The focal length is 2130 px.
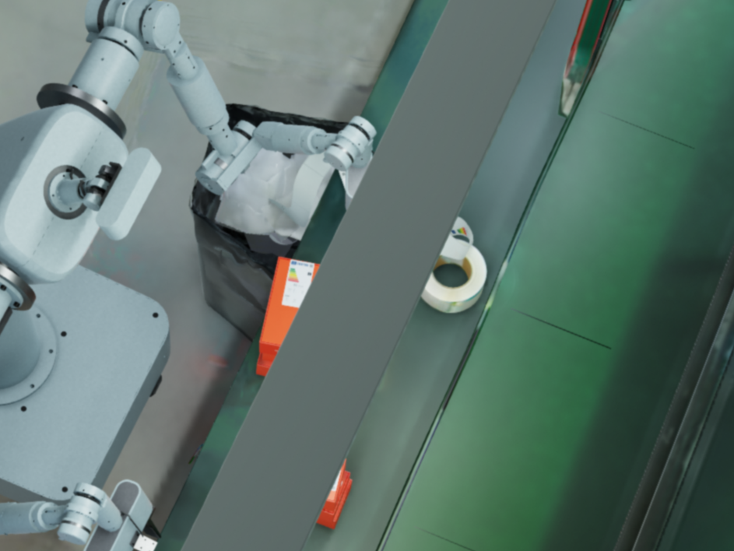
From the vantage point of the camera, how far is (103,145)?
3.621 m

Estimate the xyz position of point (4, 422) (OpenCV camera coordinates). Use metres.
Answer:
(-0.767, 0.310, 4.500)

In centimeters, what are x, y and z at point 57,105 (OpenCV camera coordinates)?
(-53.6, -29.5, 369.4)

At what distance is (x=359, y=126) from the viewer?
3.828 meters

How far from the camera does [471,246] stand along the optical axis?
13.985 ft

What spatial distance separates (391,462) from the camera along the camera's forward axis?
13.587 feet

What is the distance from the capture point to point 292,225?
4.523m

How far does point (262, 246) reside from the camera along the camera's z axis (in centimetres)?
475.1

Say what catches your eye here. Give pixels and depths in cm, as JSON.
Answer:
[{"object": "orange box", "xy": [279, 313], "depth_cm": 407.0}, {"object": "white label strip", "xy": [316, 173], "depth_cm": 439.1}]

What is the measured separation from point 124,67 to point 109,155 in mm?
184

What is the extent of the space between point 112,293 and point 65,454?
14.76 inches

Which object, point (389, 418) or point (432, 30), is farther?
point (432, 30)

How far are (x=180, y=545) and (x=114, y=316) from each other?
724 mm

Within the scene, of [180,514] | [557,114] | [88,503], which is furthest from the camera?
[557,114]

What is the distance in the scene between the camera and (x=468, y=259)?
167.36 inches

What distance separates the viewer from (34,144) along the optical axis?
3.548m

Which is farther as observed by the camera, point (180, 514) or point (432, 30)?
point (432, 30)

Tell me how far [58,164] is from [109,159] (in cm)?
10.1
